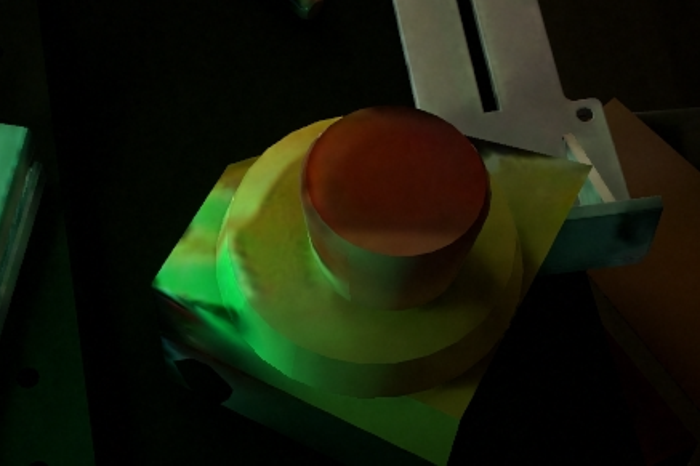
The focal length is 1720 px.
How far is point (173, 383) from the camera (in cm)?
44.3
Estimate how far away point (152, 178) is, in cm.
47.6
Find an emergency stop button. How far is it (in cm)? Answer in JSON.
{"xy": [398, 215], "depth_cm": 35.5}
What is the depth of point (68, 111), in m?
0.490
